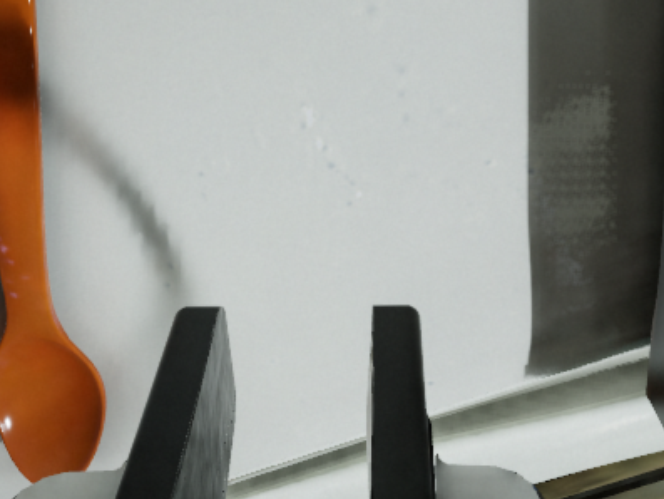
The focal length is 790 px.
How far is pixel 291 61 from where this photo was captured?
0.196 meters

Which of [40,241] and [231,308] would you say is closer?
[40,241]

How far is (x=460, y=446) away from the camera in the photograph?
0.889ft

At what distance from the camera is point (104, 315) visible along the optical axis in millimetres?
232

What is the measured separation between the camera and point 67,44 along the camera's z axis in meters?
0.196

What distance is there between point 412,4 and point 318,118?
0.118 feet

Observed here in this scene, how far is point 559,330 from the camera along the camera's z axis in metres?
0.230

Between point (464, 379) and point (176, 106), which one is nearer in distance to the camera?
point (176, 106)

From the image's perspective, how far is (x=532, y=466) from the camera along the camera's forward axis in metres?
0.315

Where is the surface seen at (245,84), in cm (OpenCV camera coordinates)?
(-2.1, -4.1, 19.9)

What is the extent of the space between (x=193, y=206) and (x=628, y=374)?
0.538 ft

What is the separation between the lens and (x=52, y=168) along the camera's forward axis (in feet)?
0.691

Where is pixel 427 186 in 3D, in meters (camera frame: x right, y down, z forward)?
(0.025, -0.017, 0.211)

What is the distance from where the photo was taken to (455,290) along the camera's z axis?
0.225 m

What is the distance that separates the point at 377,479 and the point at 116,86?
14.5cm

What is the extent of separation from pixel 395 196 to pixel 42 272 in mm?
95

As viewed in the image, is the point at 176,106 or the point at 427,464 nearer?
the point at 427,464

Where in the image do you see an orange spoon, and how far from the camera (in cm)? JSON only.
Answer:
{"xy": [56, 432], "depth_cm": 24.4}
